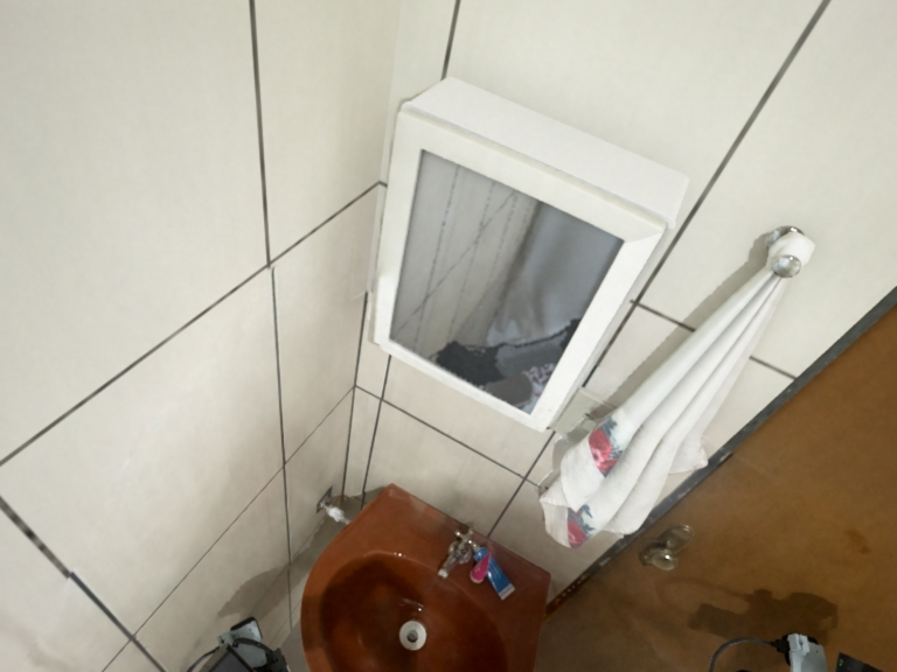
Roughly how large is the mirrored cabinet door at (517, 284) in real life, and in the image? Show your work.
Real size ≈ 28.2 cm
Edges: (383, 217), (605, 328)
Size in pixels = √((605 - 383)² + (328 - 217)²) = 248 px
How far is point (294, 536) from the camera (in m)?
1.255
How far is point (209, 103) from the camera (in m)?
0.433
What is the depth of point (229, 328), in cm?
61.0
